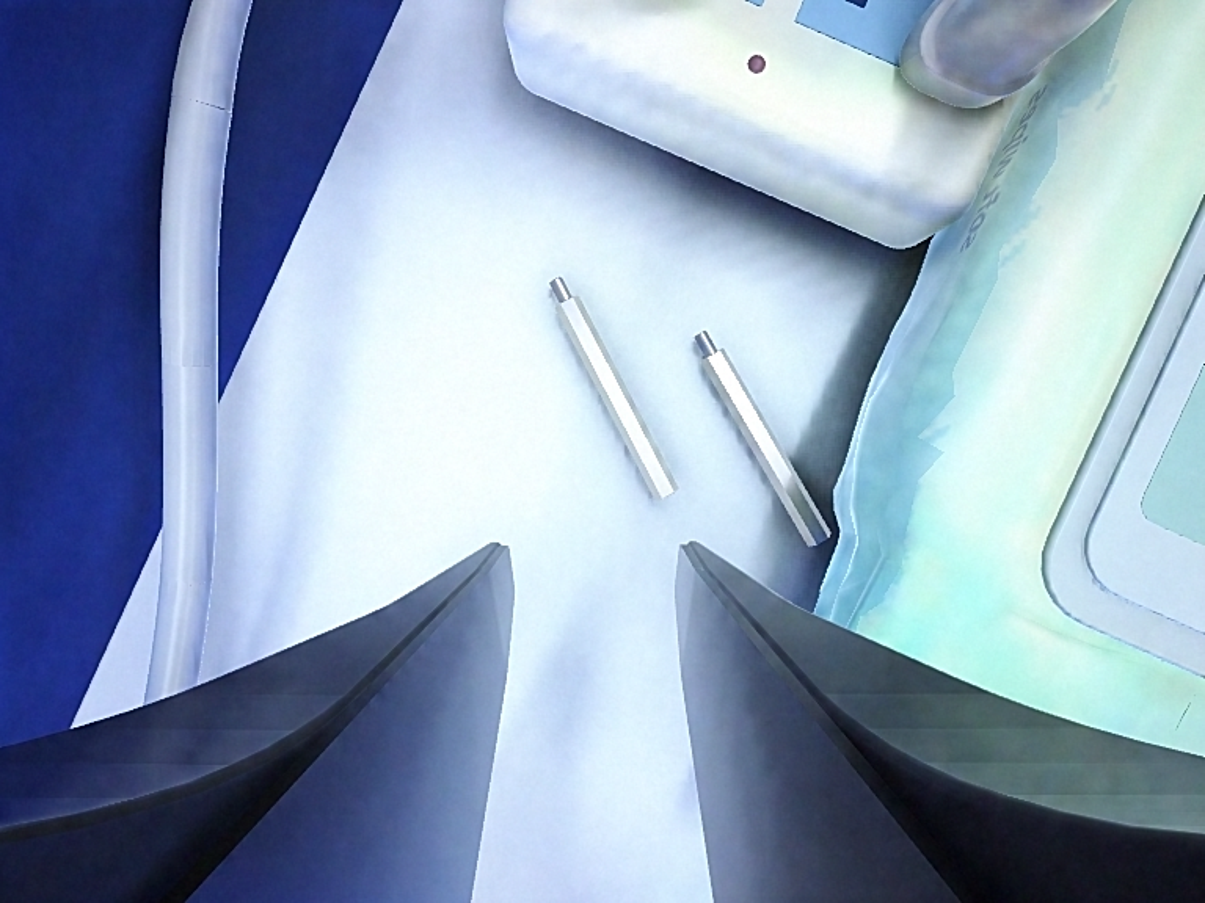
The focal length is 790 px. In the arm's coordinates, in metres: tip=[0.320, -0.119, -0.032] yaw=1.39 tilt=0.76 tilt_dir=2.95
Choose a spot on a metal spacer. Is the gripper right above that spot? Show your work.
Metal spacer: pixel (611, 391)
Spot straight below the gripper: (596, 520)
Gap right in the picture ~ 0.003 m
Gap up in the picture ~ 0.027 m
Picture right, in the arm's axes = (cos(yaw), sin(yaw)) = (cos(1.39), sin(1.39)) = (0.180, 0.984)
Picture up, in the arm's axes = (-sin(yaw), cos(yaw)) = (-0.984, 0.180)
Move = gap right * picture right + gap up * picture up = 0.003 * (0.180, 0.984) + 0.027 * (-0.984, 0.180) = (-0.026, 0.008) m
Goal = tip + move = (0.320, -0.119) + (-0.026, 0.008) = (0.294, -0.111) m
Distance to move = sqrt((-0.026)**2 + 0.008**2) = 0.027 m
Lined up (within 0.02 m)? 0.027 >= 0.02, so no
